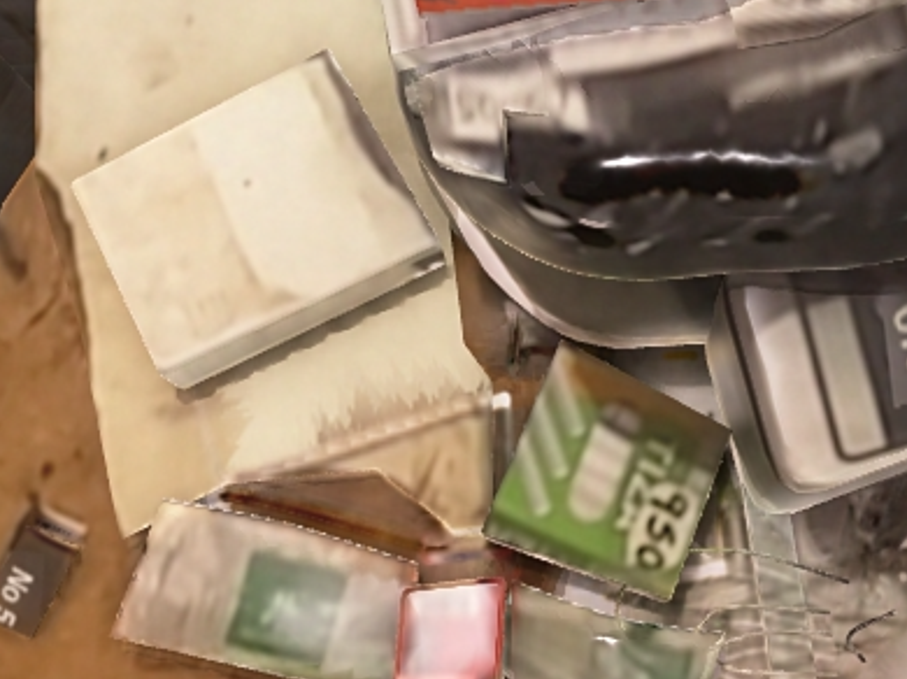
What is the distance between the camera and the off-white box located at x=294, y=173?
[A] 24.5 cm
[B] 48.0 cm
Answer:
B
What is the distance between the camera and the small dark rectangular block?
[A] 26.1 cm
[B] 47.4 cm
Answer:
B
What is the distance between the camera and the small green box located at x=610, y=496?
[A] 100.6 cm
[B] 149.5 cm
[C] 67.7 cm
[D] 45.6 cm
Answer:
D
What is the distance between the camera and the packet located at x=180, y=577?
[A] 23.0 cm
[B] 45.8 cm
[C] 64.7 cm
[D] 32.4 cm
Answer:
B
How wide do my fingers need to spread to hold the small green box located at x=610, y=496?
[A] 4.0 cm
[B] 6.7 cm
Answer:
B
